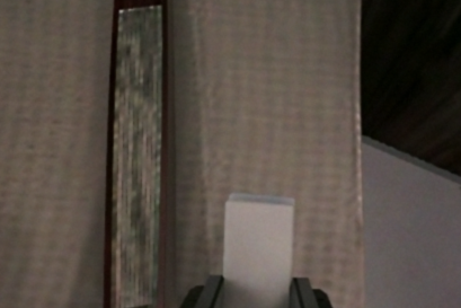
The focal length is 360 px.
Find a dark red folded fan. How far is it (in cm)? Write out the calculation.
Position in the image: (133, 263)
Endpoints: (108, 102), (174, 102)
Span in pixels = 174 - 108 = 66 px
Real span: about 3.8 cm
Distance from the camera = focal length * real span / span in pixels = 360 * 3.8 / 66 = 20.7 cm
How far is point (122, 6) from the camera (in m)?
0.221
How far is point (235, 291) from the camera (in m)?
0.150
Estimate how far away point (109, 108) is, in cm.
20.5
